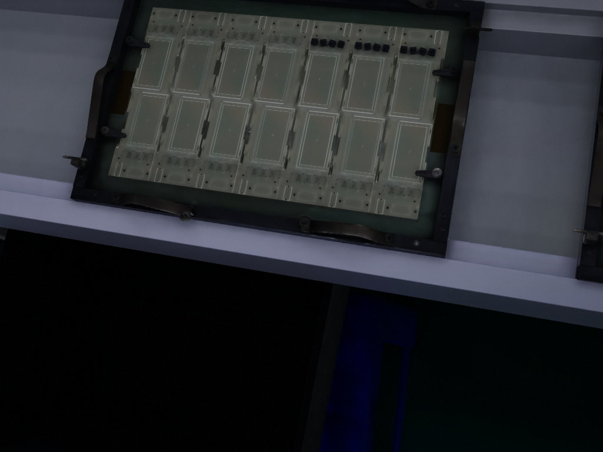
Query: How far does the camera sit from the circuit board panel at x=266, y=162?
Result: 0.666 metres.
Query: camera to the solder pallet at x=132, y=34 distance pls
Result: 0.733 metres.
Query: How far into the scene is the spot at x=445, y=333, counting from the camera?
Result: 1.308 metres.
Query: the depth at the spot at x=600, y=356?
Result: 1.247 metres.
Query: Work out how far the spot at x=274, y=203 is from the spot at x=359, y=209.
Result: 0.080 metres.
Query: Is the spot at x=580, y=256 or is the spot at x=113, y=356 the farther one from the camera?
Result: The spot at x=113, y=356.
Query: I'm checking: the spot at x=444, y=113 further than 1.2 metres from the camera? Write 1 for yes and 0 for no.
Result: 0
